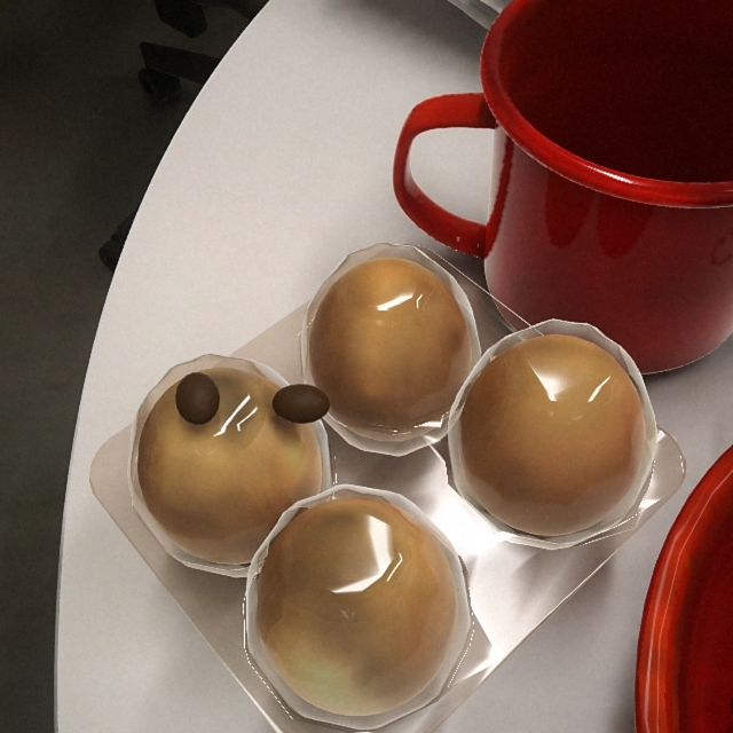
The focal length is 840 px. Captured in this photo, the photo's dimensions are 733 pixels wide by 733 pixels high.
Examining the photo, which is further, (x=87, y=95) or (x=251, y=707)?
(x=87, y=95)

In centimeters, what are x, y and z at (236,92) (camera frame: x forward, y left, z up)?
(33.2, 5.1, 10.8)

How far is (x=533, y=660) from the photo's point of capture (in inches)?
7.94

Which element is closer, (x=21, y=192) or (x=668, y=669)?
(x=668, y=669)

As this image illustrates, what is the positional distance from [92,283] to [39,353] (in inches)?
5.29

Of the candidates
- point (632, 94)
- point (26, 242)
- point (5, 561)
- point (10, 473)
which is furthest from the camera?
point (26, 242)

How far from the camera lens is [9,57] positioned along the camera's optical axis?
157.1 centimetres

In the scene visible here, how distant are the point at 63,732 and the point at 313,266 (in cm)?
15.3

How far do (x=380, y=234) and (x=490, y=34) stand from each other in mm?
86

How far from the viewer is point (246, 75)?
1.109 feet

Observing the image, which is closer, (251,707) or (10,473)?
(251,707)

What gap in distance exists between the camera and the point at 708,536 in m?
0.16

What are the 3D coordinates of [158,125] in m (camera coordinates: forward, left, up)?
(1.436, 0.354, 0.410)

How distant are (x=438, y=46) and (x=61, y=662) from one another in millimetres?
264

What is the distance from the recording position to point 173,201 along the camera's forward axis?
0.30m

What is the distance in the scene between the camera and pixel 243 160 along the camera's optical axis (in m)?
0.31

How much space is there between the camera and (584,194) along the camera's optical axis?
19.3 cm

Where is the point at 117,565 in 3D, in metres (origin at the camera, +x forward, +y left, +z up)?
(0.221, 0.065, -0.052)

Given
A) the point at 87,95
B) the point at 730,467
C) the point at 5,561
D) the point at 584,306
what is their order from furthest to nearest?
the point at 87,95 > the point at 5,561 > the point at 584,306 > the point at 730,467

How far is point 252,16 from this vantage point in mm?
787

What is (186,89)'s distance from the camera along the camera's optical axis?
148.8 centimetres

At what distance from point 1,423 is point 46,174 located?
18.78 inches
